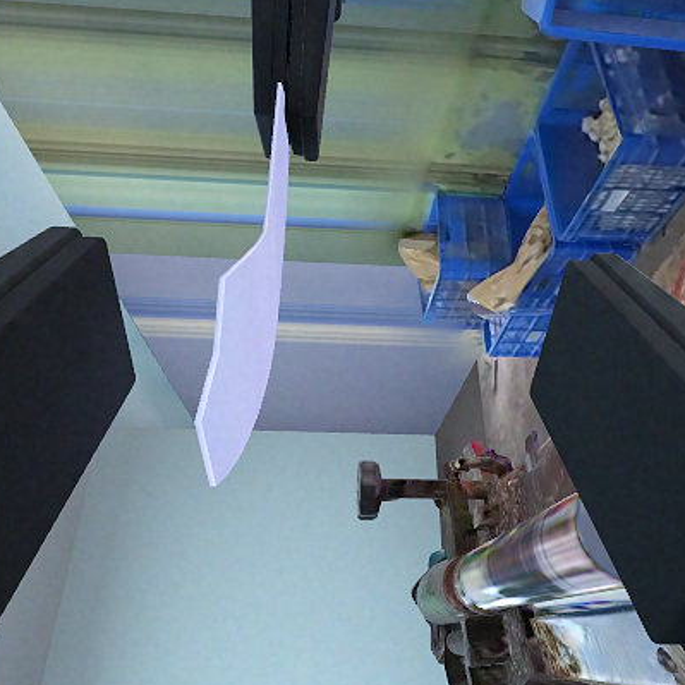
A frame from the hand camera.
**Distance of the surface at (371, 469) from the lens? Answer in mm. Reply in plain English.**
Relative to the camera, the surface at (371, 469) sits at a depth of 380 millimeters.

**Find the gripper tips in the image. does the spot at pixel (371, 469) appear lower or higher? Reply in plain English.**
The spot at pixel (371, 469) is lower in the image.

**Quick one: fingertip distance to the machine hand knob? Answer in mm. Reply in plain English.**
The straight-line distance between the gripper tips and the machine hand knob is 309 millimeters.

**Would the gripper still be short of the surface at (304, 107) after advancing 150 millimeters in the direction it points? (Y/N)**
N

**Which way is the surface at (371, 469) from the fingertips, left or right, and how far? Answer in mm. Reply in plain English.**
The left/right gap between the gripper fingers and the surface at (371, 469) measures 16 millimeters right.

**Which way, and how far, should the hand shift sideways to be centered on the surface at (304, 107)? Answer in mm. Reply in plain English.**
The horizontal offset in the image from the tool tip to the surface at (304, 107) is 8 millimeters left.

